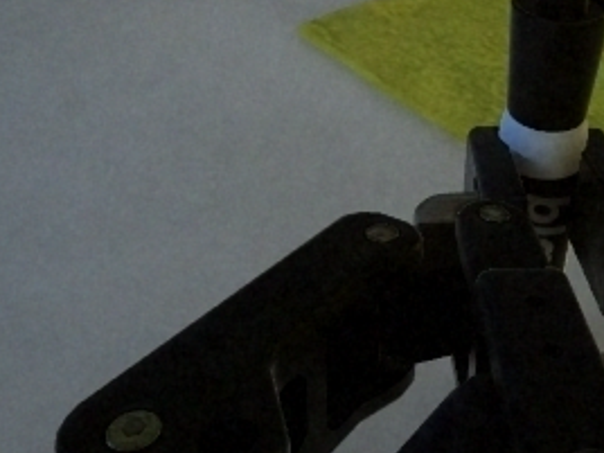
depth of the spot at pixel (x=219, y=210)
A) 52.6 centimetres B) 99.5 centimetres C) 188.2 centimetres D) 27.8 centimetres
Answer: D
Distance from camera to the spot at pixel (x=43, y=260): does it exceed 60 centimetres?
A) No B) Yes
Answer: A
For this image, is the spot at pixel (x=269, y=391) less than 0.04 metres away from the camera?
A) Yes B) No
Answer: B
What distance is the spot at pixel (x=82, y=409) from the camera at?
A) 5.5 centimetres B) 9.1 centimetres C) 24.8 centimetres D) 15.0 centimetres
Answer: B
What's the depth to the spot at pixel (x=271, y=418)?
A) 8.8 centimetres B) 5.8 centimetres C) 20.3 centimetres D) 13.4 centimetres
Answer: A
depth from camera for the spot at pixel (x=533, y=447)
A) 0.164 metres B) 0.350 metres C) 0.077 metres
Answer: C
